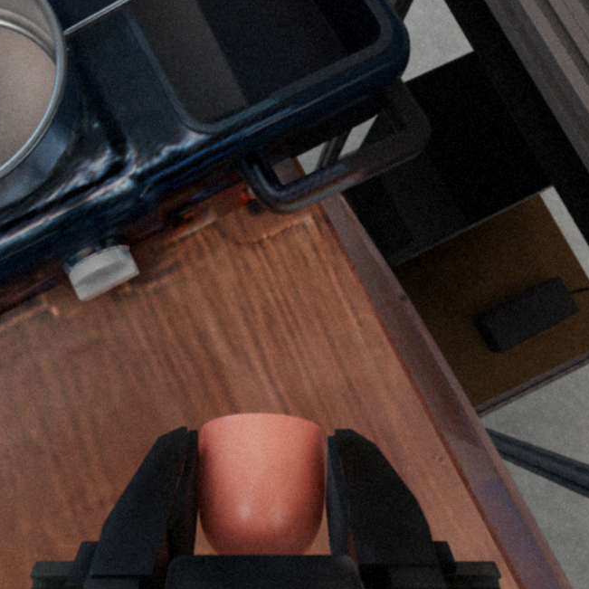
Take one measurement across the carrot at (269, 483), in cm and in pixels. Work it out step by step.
Real size ≈ 3.5 cm
Edge pixels: (198, 483), (324, 483)
Apparent size = 324 − 198 = 126 px
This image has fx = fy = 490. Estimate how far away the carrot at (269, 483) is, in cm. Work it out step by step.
Depth = focal length × real size ÷ apparent size = 490 × 3.5 ÷ 126 = 13.6 cm
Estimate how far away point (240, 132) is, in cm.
20.3
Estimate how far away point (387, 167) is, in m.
0.22
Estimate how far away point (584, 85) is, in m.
0.23
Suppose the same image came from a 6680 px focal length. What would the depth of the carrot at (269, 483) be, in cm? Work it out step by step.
Depth = focal length × real size ÷ apparent size = 6680 × 3.5 ÷ 126 = 185.6 cm
